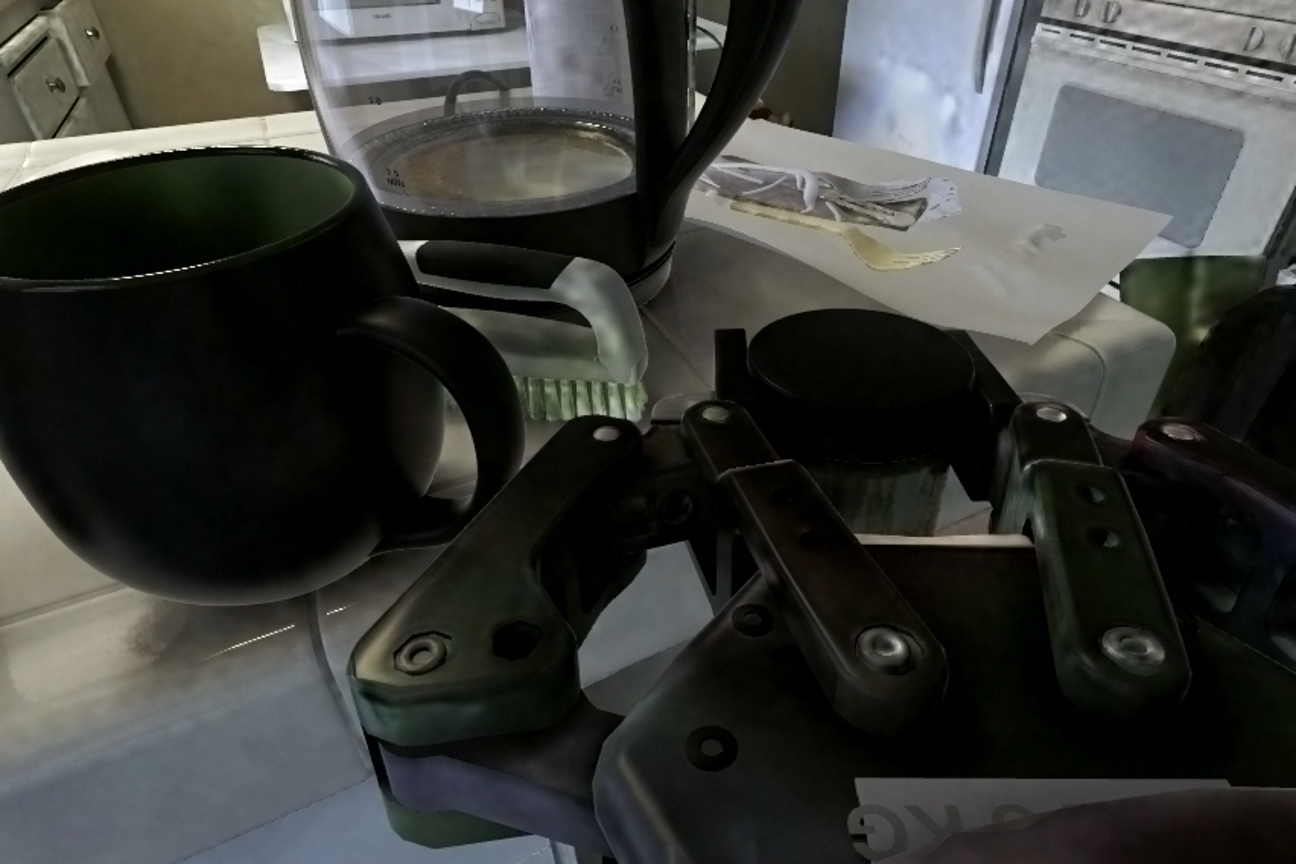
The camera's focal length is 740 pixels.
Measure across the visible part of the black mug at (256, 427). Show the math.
Actual size ≈ 12.9 cm
Endpoints: (160, 152), (313, 591)
Size in the image = √((313 - 160)² + (591 - 152)²) = 465 px
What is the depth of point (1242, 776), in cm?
7.0
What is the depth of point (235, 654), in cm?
19.3
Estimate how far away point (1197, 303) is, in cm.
160.6
